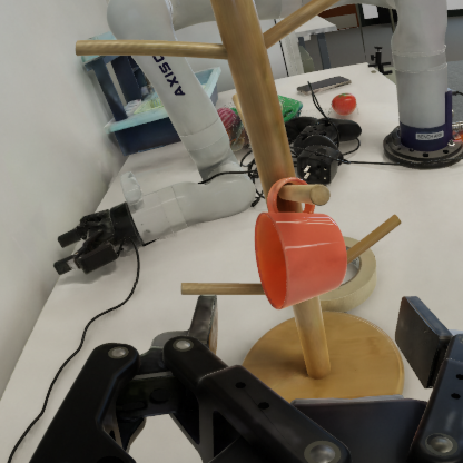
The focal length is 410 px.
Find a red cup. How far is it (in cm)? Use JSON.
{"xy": [289, 269], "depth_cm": 21.2}
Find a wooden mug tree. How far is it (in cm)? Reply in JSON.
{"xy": [243, 40], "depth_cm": 19.4}
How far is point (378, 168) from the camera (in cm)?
67.0
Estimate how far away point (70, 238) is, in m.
0.677
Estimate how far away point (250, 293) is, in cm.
29.7
